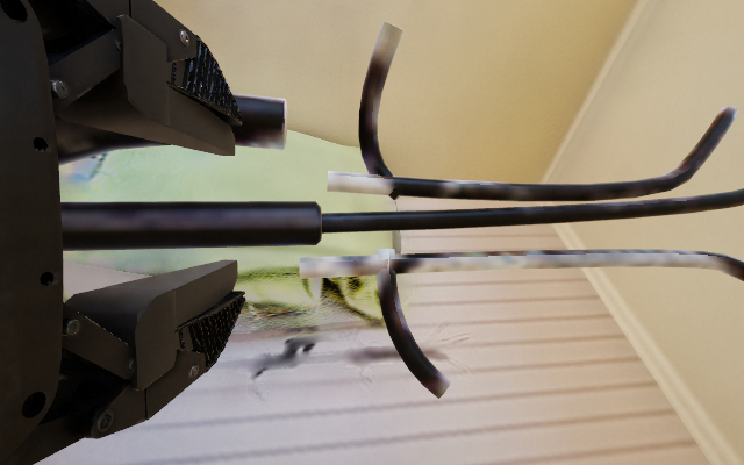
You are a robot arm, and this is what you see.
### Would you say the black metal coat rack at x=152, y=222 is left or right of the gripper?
Left.

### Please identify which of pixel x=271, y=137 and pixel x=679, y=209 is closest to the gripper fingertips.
Pixel x=271, y=137.

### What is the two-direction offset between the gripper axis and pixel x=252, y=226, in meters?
0.014 meters to the left; 0.013 meters down.

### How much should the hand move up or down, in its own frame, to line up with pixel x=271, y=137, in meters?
0.054 meters up.

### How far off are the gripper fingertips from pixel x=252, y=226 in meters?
0.056 meters.

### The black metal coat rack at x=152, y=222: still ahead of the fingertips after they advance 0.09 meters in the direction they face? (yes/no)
No.

